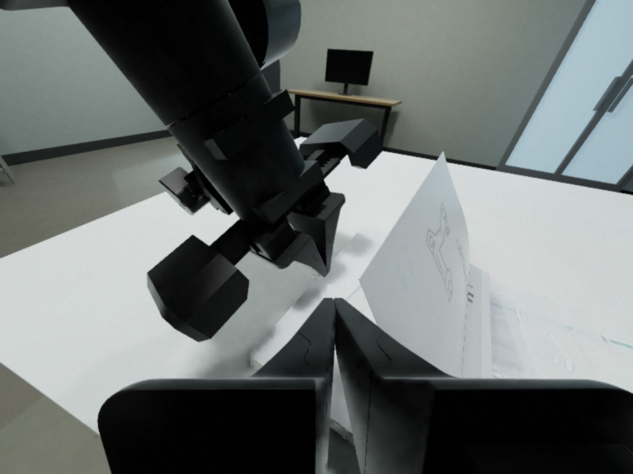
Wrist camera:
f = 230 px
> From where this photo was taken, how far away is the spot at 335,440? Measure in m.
0.139
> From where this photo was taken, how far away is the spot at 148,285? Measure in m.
0.132
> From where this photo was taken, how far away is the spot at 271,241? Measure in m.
0.141
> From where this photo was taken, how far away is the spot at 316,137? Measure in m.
0.187
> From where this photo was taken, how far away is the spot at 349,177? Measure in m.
0.510
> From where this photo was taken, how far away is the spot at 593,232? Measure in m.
0.385
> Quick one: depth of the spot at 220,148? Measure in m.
0.101
